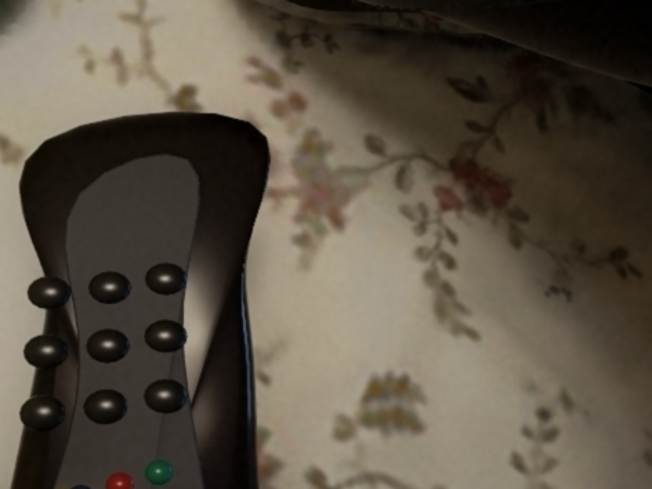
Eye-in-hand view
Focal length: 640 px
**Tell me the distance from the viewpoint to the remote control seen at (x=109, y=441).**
11.7 centimeters

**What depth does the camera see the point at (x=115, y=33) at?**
20.4 centimeters

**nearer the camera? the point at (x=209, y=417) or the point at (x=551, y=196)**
the point at (x=209, y=417)

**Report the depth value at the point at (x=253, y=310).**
18.9 centimeters

